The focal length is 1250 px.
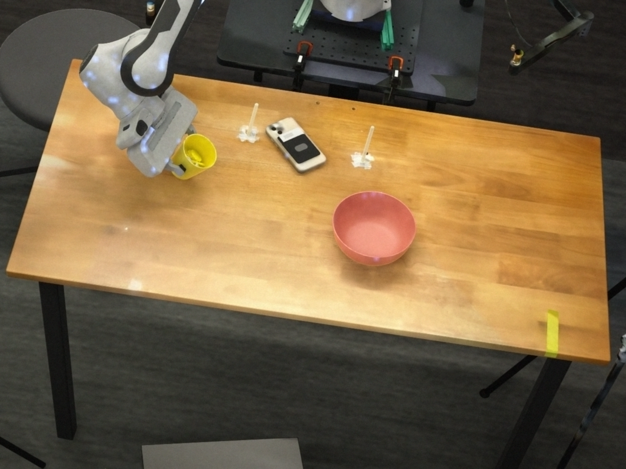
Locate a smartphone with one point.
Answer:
(298, 153)

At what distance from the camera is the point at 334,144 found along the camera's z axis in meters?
2.72

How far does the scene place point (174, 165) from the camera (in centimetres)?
251.5

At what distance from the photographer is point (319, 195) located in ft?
8.61

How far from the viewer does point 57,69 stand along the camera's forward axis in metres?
3.14

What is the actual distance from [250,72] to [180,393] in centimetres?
115.8

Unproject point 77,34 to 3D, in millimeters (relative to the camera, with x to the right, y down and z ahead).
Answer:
(-607, -514, 3220)

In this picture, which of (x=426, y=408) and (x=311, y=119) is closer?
(x=311, y=119)

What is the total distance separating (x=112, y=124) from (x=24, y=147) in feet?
3.26

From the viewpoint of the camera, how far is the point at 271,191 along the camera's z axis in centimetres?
261.8

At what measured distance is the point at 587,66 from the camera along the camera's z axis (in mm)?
4047

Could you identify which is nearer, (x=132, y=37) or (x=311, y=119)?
(x=132, y=37)

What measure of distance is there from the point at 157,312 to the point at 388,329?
1025 millimetres

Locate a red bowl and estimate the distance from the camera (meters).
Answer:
(356, 223), 2.581 meters

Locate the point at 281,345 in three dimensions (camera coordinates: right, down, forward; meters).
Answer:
(-0.081, 0.292, 3.278)

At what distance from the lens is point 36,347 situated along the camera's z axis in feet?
10.49

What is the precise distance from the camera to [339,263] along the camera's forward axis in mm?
2522

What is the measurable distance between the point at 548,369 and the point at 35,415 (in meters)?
1.28

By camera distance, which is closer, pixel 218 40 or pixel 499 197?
pixel 499 197
